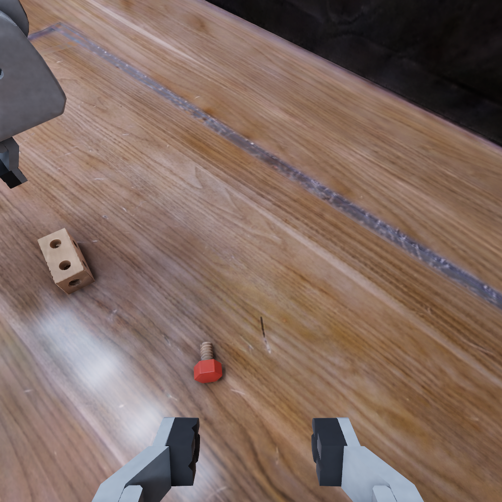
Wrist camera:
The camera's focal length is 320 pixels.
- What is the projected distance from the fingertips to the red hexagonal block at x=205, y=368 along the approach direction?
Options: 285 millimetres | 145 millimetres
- 145 millimetres
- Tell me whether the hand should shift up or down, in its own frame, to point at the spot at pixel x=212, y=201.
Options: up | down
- up
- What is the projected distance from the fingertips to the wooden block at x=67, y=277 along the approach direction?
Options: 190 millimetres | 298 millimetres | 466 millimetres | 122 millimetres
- 190 millimetres
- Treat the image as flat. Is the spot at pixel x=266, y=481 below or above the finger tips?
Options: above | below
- below
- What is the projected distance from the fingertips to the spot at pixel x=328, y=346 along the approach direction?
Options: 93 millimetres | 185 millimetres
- 185 millimetres
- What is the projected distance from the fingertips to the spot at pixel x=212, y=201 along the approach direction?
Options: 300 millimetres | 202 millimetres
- 300 millimetres
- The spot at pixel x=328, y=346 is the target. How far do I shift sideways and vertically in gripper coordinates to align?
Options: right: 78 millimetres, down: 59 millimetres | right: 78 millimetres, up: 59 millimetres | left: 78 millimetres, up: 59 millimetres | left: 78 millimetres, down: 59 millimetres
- right: 78 millimetres, down: 59 millimetres
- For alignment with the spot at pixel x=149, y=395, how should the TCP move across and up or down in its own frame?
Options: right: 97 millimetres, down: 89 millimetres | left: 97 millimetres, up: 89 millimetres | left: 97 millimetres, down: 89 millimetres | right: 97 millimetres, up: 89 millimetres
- left: 97 millimetres, down: 89 millimetres
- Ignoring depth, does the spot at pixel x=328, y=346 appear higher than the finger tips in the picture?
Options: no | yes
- yes
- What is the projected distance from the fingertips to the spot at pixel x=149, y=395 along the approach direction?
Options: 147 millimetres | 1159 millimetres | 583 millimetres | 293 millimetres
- 147 millimetres
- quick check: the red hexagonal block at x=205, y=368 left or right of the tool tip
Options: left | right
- left
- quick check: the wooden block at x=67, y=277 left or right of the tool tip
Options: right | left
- left
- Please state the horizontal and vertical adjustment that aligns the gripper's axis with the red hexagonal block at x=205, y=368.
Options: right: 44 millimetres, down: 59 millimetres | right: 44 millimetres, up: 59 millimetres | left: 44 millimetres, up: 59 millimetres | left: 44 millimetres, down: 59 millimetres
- left: 44 millimetres, down: 59 millimetres
